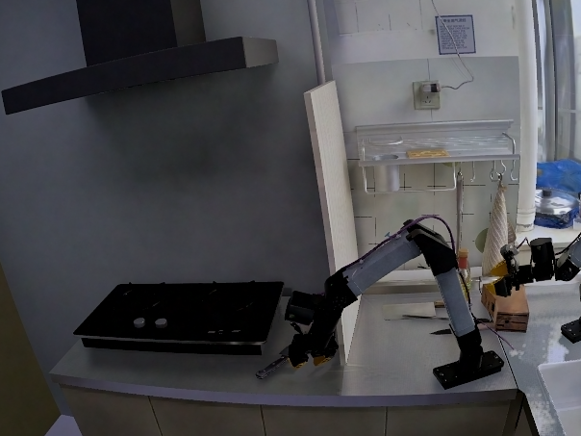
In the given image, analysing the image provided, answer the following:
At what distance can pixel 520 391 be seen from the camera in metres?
1.107

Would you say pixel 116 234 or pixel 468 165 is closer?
pixel 468 165

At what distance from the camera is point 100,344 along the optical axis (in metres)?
1.419

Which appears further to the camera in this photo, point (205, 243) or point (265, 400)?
point (205, 243)

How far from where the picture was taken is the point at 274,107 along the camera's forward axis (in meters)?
1.462

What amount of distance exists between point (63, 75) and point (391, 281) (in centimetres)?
124.5

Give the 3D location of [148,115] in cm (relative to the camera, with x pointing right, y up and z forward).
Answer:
(-48.9, 35.7, 153.1)

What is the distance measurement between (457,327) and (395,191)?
46.5cm

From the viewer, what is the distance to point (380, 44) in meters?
1.344

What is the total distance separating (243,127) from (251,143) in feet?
0.197

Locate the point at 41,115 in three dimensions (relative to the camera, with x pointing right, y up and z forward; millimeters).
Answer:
(-956, 407, 1585)

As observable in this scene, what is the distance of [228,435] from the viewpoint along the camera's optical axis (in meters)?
1.284

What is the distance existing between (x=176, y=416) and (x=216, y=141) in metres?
0.901

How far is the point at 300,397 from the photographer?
3.851 feet

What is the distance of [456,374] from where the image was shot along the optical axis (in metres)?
1.127

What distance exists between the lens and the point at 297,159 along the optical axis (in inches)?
59.55

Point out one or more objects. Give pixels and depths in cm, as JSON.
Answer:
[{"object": "black gas hob", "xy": [253, 309], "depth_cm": 148.0}, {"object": "silver wall rack", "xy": [492, 140], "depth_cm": 138.5}, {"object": "striped towel", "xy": [499, 234], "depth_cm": 140.2}]

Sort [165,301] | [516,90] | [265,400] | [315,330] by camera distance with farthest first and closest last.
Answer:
1. [165,301]
2. [516,90]
3. [265,400]
4. [315,330]
